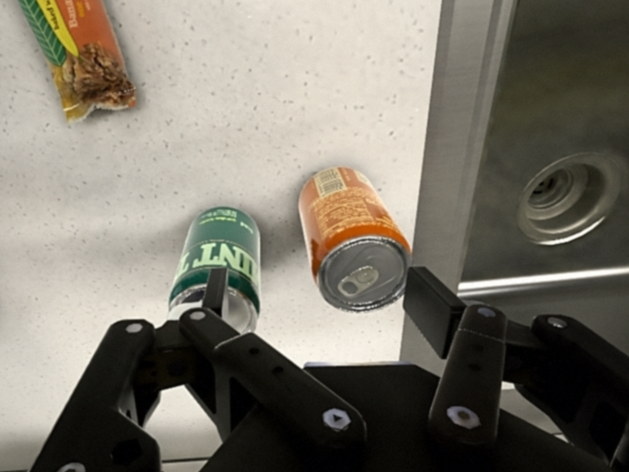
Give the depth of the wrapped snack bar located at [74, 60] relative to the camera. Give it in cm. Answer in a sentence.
From where the picture was taken, the wrapped snack bar located at [74, 60] is about 20.5 cm away.

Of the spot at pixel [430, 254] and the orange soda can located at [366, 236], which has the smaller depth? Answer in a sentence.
Looking at the spot at pixel [430, 254] and the orange soda can located at [366, 236], the camera sits closer to the orange soda can located at [366, 236].

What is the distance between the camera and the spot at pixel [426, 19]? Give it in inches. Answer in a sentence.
Along the camera's viewing axis, the spot at pixel [426, 19] is 9.9 in out.

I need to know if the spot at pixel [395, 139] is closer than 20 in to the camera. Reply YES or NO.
YES

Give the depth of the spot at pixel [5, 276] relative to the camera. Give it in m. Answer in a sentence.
The range from the camera to the spot at pixel [5, 276] is 0.299 m.

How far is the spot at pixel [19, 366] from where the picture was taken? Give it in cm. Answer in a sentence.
From the lens, the spot at pixel [19, 366] is about 35.7 cm away.

